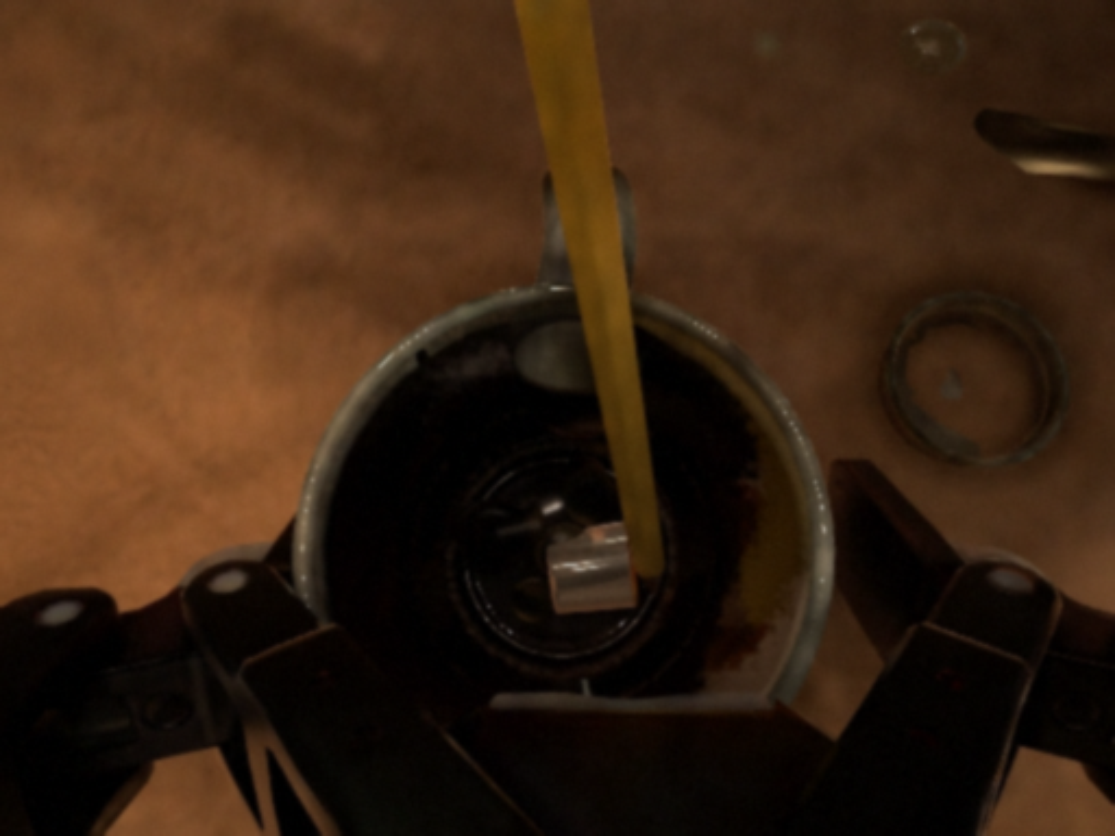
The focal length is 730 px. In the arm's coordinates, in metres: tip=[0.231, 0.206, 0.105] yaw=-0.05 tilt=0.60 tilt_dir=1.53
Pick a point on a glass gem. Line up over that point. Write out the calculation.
Glass gem: at (928, 51)
Spot straight below the gripper: (593, 484)
Offset right in the image ≈ 0.099 m
Offset up in the image ≈ 0.128 m
Image right, in the arm's axes = (cos(yaw), sin(yaw)) = (cos(-0.05), sin(-0.05)) = (0.999, -0.050)
Image up, in the arm's axes = (-sin(yaw), cos(yaw)) = (0.050, 0.999)
Move = offset right × image right + offset up × image up = 0.099 × (0.999, -0.050) + 0.128 × (0.050, 0.999) = (0.105, 0.123) m
Goal = tip + move = (0.231, 0.206) + (0.105, 0.123) = (0.336, 0.329) m
Distance to move = √(0.105² + 0.123²) = 0.162 m
Lined up before the move (within 0.02 m)? 0.162 ≥ 0.02, so no
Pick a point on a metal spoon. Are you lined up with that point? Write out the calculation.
Metal spoon: at (1009, 136)
Spot straight below the gripper: (593, 484)
Offset right in the image ≈ 0.119 m
Offset up in the image ≈ 0.101 m
Image right, in the arm's axes = (cos(yaw), sin(yaw)) = (cos(-0.05), sin(-0.05)) = (0.999, -0.050)
Image up, in the arm's axes = (-sin(yaw), cos(yaw)) = (0.050, 0.999)
Move = offset right × image right + offset up × image up = 0.119 × (0.999, -0.050) + 0.101 × (0.050, 0.999) = (0.124, 0.095) m
Goal = tip + move = (0.231, 0.206) + (0.124, 0.095) = (0.355, 0.301) m
Distance to move = √(0.124² + 0.095²) = 0.156 m
Lined up (within 0.02 m)? 0.156 ≥ 0.02, so no
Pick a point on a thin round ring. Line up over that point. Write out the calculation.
Thin round ring: at (898, 408)
Spot straight below the gripper: (593, 484)
Offset right in the image ≈ 0.078 m
Offset up in the image ≈ 0.022 m
Image right, in the arm's axes = (cos(yaw), sin(yaw)) = (cos(-0.05), sin(-0.05)) = (0.999, -0.050)
Image up, in the arm's axes = (-sin(yaw), cos(yaw)) = (0.050, 0.999)
Move = offset right × image right + offset up × image up = 0.078 × (0.999, -0.050) + 0.022 × (0.050, 0.999) = (0.079, 0.018) m
Goal = tip + move = (0.231, 0.206) + (0.079, 0.018) = (0.310, 0.224) m
Distance to move = √(0.079² + 0.018²) = 0.081 m
Lined up before the move (within 0.02 m)? 0.081 ≥ 0.02, so no
